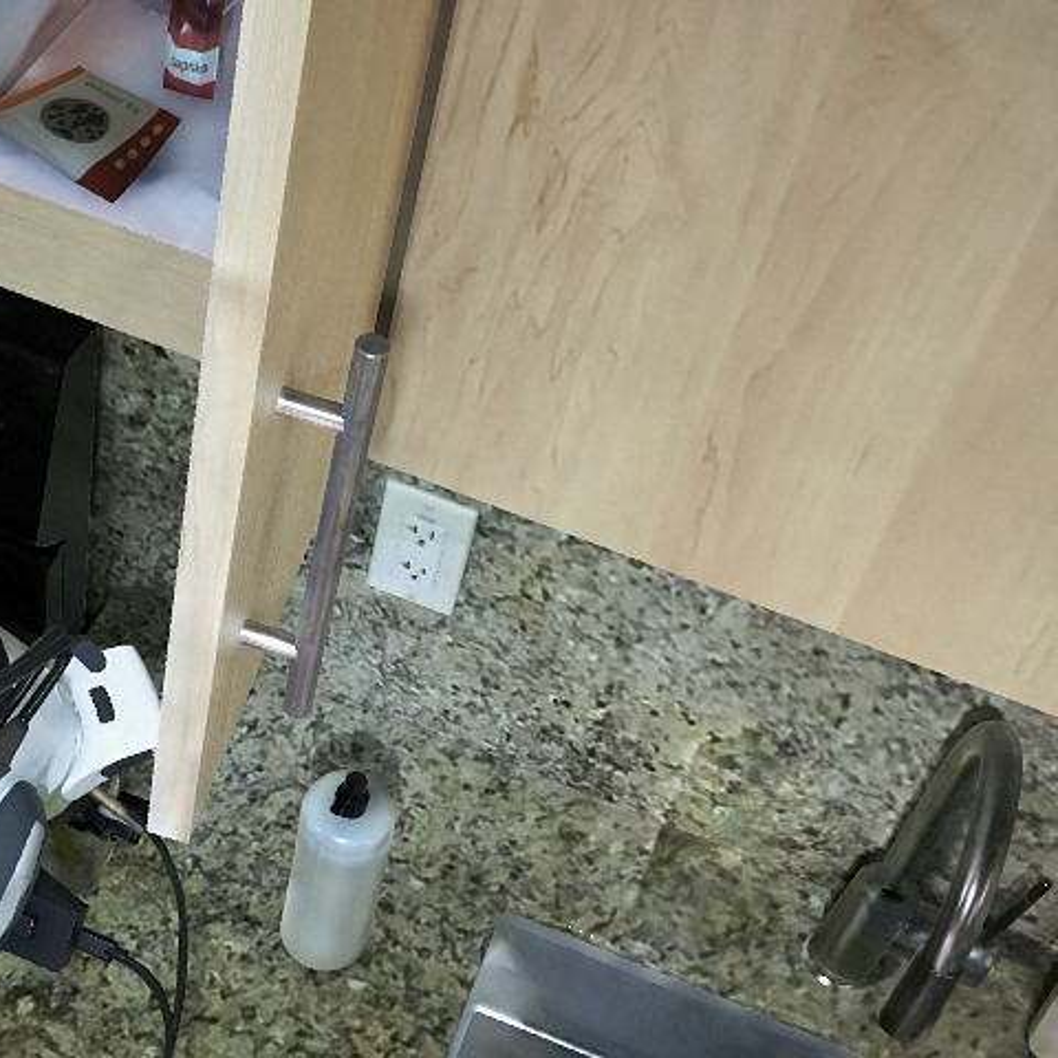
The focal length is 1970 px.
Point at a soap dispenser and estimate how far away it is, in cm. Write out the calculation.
Pixel: (349, 891)
Opposite edges: (293, 861), (383, 879)
Apparent size = sqrt((383 - 293)^2 + (879 - 861)^2) = 92 px
Physical size: about 6.3 cm
Distance from the camera = focal length * physical size / apparent size = 1970 * 6.3 / 92 = 134.9 cm
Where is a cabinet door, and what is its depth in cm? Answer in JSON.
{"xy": [263, 437], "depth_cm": 66.2}
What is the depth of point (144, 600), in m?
1.613
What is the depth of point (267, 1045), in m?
1.389
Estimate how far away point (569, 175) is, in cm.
80.7
